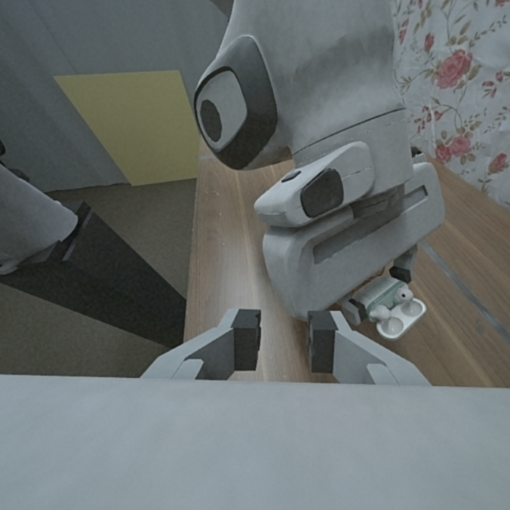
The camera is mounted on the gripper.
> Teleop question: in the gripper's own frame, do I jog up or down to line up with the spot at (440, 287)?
Down.
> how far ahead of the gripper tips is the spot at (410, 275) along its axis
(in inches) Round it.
5 in.
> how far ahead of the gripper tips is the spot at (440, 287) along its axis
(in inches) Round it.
9 in.
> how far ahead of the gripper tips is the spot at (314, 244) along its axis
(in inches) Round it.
2 in.
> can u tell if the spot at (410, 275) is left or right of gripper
Right.
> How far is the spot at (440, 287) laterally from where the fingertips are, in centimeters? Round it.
Right 28 cm.
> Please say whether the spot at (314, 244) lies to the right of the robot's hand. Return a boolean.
True
